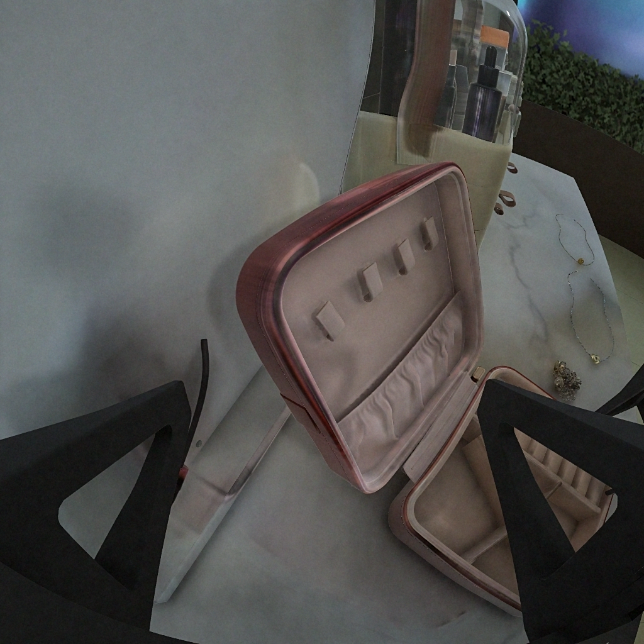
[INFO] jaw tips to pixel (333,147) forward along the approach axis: 17.3 cm
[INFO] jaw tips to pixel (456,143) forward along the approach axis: 22.0 cm
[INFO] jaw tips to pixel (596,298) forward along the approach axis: 23.4 cm
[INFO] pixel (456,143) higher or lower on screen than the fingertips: higher
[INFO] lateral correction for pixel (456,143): right
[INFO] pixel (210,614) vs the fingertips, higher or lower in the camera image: lower
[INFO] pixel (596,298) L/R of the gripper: right
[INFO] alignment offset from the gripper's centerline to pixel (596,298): right: 35.7 cm; down: 4.9 cm
